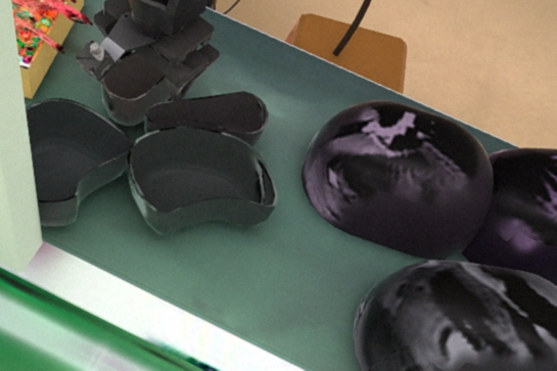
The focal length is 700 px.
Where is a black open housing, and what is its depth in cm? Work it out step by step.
Position in the image: (228, 185)
Opposite edges: (129, 184), (269, 171)
Size in the image = √((269 - 129)² + (184 - 171)²) = 141 px
Actual size ≈ 14.9 cm
Depth = focal length · actual size / size in the image = 700 · 14.9 / 141 = 74.0 cm
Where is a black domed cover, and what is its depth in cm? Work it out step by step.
Position in the image: (390, 199)
Opposite edges: (308, 146), (489, 206)
Size in the image = √((489 - 308)² + (206 - 146)²) = 191 px
Actual size ≈ 20.4 cm
Depth = focal length · actual size / size in the image = 700 · 20.4 / 191 = 74.8 cm
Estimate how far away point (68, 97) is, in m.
0.827
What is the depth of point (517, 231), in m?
0.747
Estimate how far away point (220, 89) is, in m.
0.872
